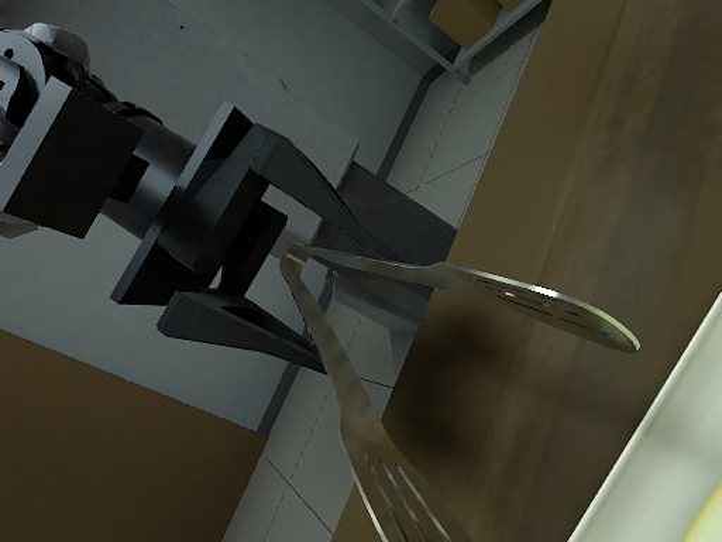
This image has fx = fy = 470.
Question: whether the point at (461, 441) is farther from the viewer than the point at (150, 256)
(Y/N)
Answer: Y

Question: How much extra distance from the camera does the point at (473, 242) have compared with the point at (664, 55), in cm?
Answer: 8.4

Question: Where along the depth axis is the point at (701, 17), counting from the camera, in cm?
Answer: 26.8

